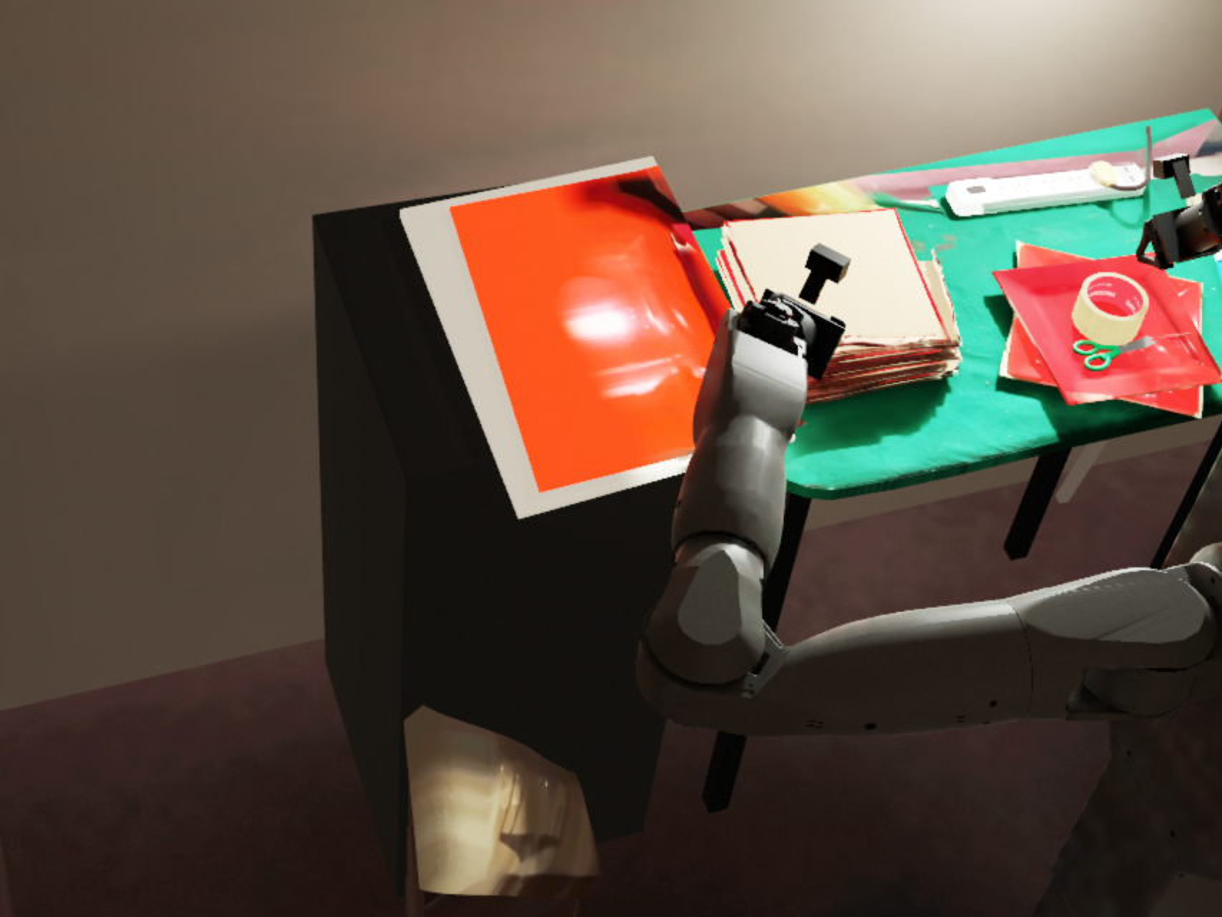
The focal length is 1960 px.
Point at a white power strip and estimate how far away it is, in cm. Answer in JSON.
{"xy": [1006, 194], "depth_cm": 276.5}
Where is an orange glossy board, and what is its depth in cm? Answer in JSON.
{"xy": [573, 321], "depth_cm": 245.6}
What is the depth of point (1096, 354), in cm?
257.6
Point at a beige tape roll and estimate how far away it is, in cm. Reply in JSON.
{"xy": [1122, 290], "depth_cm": 263.7}
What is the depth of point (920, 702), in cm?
175.6
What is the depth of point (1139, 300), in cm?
261.6
